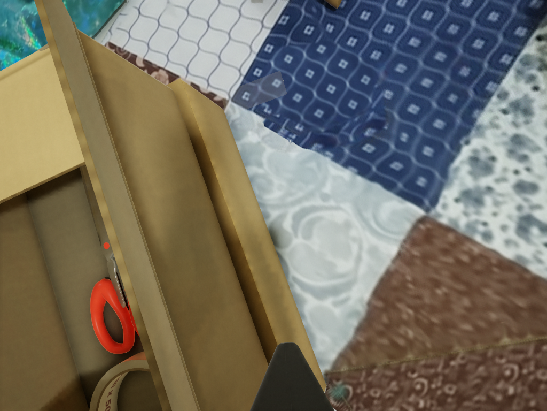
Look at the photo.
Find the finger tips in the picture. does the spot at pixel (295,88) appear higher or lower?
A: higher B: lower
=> A
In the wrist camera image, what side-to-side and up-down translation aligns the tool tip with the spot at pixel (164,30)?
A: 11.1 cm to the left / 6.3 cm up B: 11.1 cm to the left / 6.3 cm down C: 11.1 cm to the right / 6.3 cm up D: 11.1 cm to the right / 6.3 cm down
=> A
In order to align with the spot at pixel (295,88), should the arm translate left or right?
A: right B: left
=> A
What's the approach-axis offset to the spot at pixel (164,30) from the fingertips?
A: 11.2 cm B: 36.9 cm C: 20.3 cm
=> B
